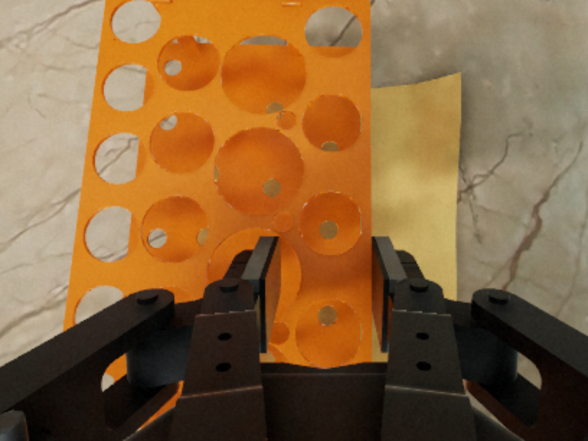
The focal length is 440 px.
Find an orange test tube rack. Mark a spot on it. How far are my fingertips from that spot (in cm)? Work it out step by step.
Where the fingertips would meet: pixel (324, 270), depth ≈ 15.2 cm
Orange test tube rack: pixel (336, 188), depth ≈ 15.2 cm
Ahead = object depth - fingertip depth = 15.2 - 15.2 = 0.0 cm
Right of the fingertips ≈ 0.4 cm
Down from the fingertips ≈ -2.8 cm
Total distance = √(ahead² + right² + down²) = √(0.0² + 0.4² + (-2.8)²) = 2.8 cm
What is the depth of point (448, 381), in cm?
7.0
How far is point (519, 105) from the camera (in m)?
0.26
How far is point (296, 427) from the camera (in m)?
0.07
